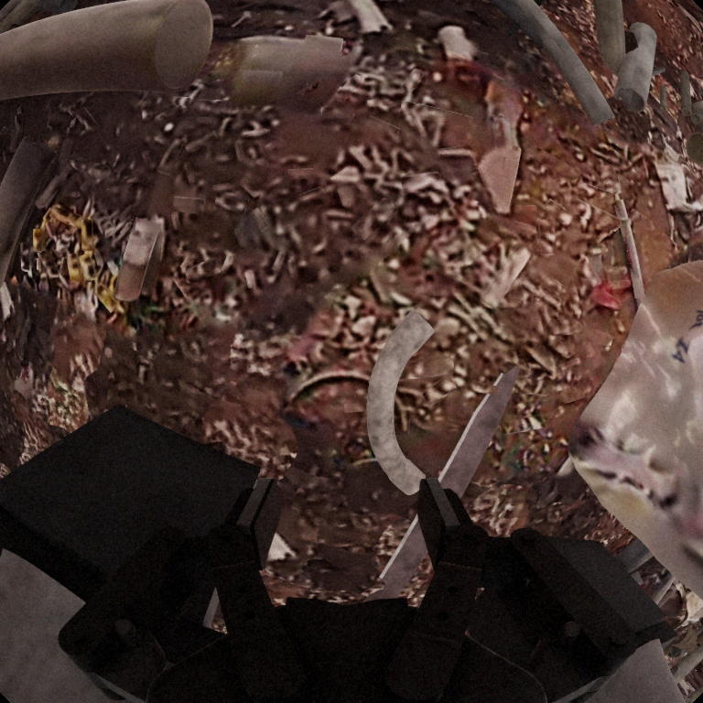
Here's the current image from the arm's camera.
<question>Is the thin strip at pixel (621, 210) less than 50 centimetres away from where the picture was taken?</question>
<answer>yes</answer>
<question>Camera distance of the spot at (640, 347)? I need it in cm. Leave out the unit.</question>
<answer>23.0</answer>
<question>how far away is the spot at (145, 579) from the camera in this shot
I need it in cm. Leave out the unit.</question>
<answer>6.5</answer>
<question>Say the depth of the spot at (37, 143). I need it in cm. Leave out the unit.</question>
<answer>18.1</answer>
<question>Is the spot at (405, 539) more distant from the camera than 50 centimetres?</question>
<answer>no</answer>
